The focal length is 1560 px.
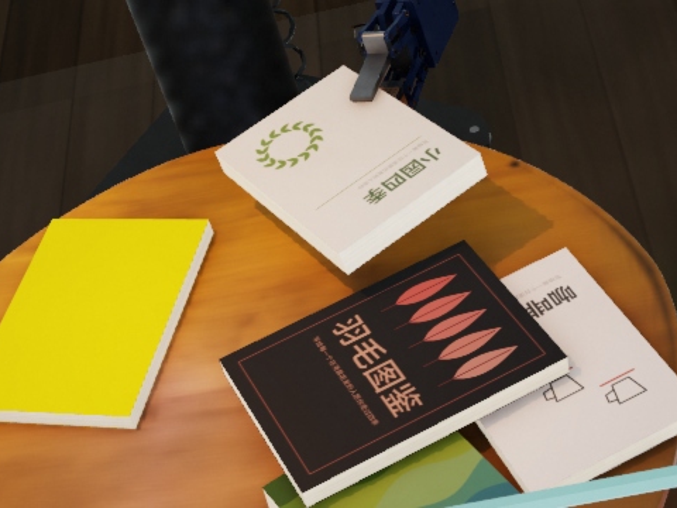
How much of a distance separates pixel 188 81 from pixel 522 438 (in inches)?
30.42

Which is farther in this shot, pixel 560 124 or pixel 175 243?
pixel 560 124

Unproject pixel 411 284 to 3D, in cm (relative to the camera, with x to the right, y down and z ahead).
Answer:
(6.1, 2.5, 130.8)

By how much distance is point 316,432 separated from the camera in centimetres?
121.0

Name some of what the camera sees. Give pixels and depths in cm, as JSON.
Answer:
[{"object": "yellow book", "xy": [117, 299], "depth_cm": 140.7}, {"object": "black book", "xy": [363, 354], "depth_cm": 126.0}, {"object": "white book", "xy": [295, 158], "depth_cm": 138.3}]

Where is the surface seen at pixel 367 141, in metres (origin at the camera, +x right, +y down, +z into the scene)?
(0.025, -0.098, 1.367)

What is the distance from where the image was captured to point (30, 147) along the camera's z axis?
9.428ft

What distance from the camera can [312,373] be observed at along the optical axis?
1.256m

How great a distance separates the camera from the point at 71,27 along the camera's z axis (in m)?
3.122

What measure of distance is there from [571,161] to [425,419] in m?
1.381

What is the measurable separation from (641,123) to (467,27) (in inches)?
17.05

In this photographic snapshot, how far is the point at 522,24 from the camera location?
2.796 metres

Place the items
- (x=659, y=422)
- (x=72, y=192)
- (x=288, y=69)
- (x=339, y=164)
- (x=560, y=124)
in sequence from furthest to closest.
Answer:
(x=72, y=192), (x=560, y=124), (x=288, y=69), (x=339, y=164), (x=659, y=422)

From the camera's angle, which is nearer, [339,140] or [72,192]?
[339,140]

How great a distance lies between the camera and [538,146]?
8.400ft

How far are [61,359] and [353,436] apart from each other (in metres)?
0.310

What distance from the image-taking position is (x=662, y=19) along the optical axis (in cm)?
271.7

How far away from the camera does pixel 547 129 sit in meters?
2.584
